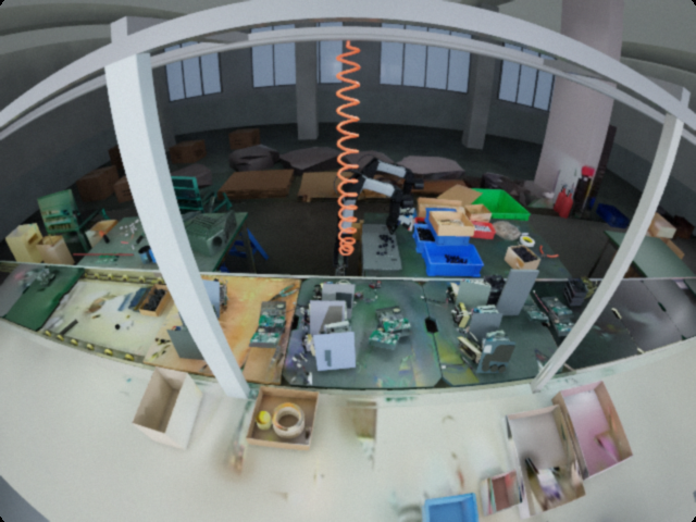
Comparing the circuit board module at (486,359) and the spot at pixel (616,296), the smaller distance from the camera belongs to the circuit board module at (486,359).
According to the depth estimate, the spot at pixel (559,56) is 31.2 centimetres from the camera.
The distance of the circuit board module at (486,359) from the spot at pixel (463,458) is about 38.1 centimetres.
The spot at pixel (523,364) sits 104.1 centimetres from the camera.
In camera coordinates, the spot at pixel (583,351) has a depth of 105.2 centimetres.
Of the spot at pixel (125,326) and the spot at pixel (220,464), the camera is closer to the spot at pixel (220,464).
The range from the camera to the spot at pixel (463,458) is 77.0 centimetres.
